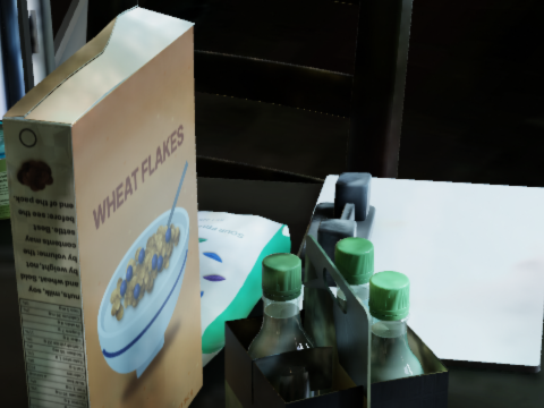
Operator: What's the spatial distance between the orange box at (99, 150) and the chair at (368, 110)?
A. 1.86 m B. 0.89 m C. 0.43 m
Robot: B
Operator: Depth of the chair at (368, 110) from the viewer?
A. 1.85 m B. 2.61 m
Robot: A
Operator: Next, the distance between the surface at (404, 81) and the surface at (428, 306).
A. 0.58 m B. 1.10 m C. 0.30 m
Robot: A
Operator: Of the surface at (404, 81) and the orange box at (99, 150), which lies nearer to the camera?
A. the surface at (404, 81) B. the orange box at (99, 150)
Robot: B
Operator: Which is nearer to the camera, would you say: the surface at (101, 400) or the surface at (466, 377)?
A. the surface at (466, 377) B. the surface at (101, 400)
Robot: B
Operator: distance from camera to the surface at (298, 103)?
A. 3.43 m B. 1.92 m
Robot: B
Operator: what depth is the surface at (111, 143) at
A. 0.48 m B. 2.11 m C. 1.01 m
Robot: C
